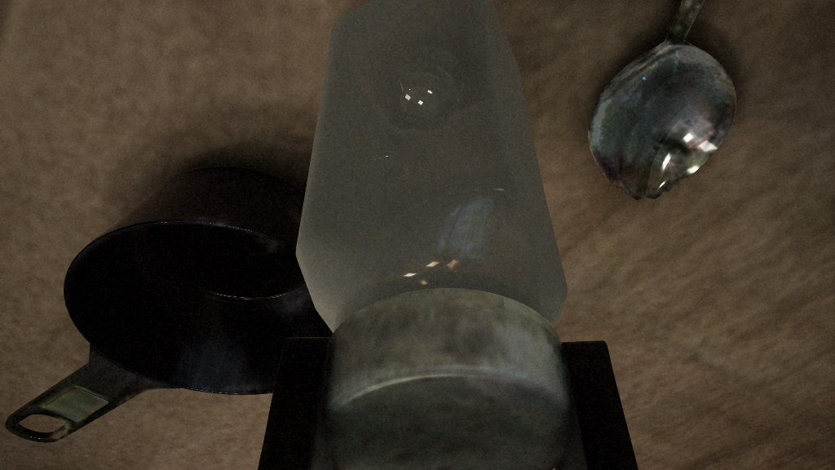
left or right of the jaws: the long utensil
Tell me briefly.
From what I can see, right.
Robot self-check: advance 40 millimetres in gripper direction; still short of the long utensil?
yes
